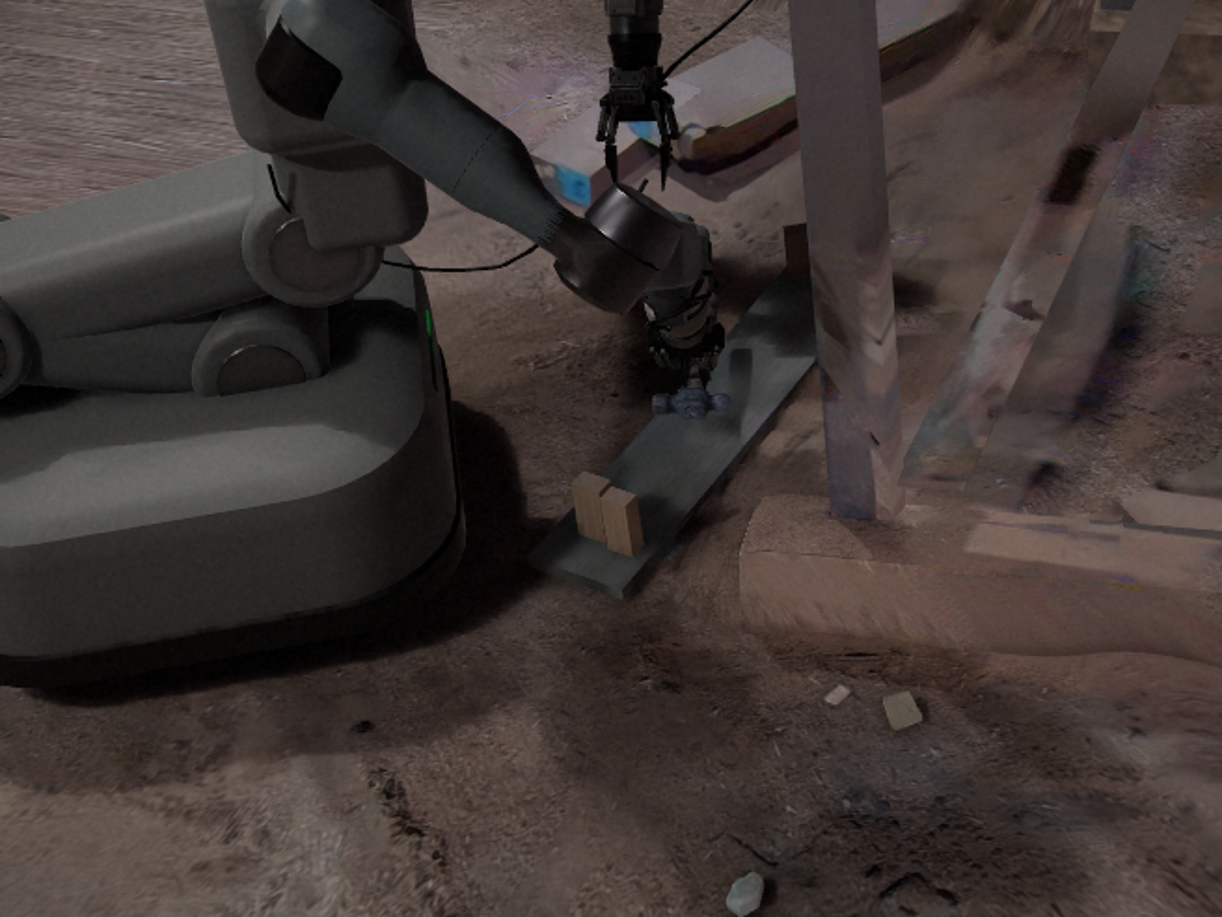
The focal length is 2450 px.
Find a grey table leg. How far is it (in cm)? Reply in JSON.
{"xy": [828, 77], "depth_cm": 238.7}
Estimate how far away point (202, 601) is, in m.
2.678
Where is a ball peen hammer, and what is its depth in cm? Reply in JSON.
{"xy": [697, 403], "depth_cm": 296.1}
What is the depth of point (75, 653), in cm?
269.3
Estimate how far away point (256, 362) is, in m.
2.735
